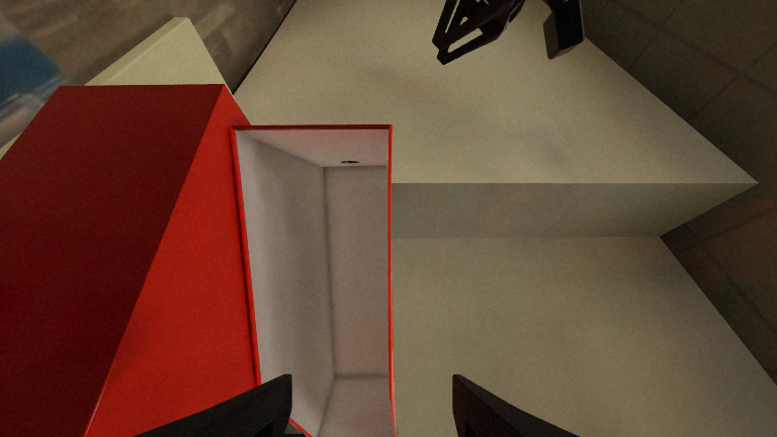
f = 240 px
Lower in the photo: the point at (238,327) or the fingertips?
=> In the photo, the fingertips appear lower than the point at (238,327).
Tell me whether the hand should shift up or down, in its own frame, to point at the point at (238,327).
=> In the tool frame, the vertical direction toward the point at (238,327) is down.
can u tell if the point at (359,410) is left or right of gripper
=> Hmm, left.
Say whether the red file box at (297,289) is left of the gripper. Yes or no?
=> Yes.
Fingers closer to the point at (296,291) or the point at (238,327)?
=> The answer is the point at (238,327).
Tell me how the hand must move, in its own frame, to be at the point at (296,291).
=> The fingertips will meet the point at (296,291) after a gripper-frame move of 10.0 cm to the left, 2.4 cm down and 18.8 cm forward.
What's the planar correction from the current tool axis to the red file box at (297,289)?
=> Go 10.0 cm to the left and 2.2 cm down.
